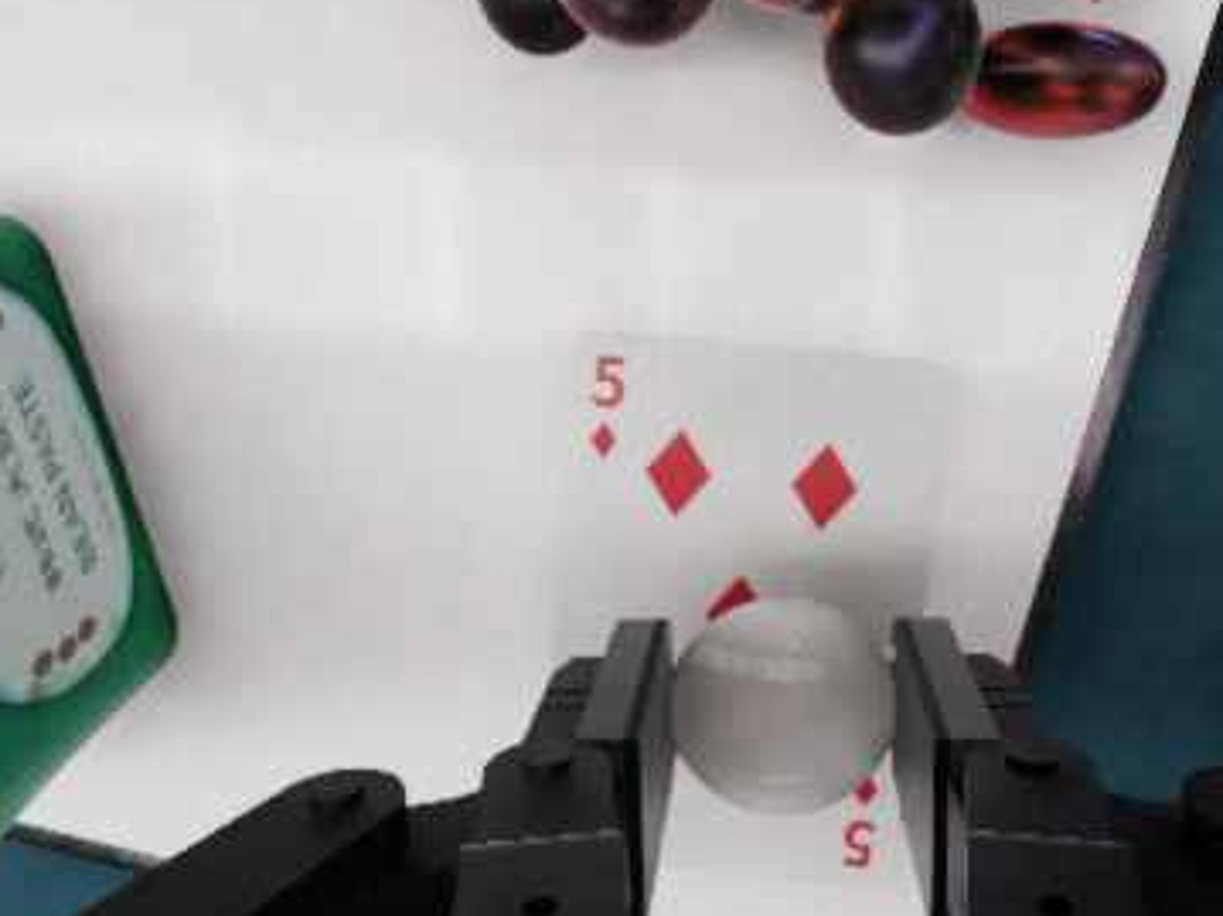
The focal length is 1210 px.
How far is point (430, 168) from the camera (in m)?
0.176
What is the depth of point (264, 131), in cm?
17.6
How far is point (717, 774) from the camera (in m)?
0.155
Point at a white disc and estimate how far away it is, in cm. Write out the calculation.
Location: (788, 713)
Endpoints: (671, 706), (895, 706)
Span in the image = 895 - 671 = 224 px
Physical span ≈ 2.8 cm
Distance = focal length · physical span / span in the image = 1210 · 2.8 / 224 = 15.1 cm
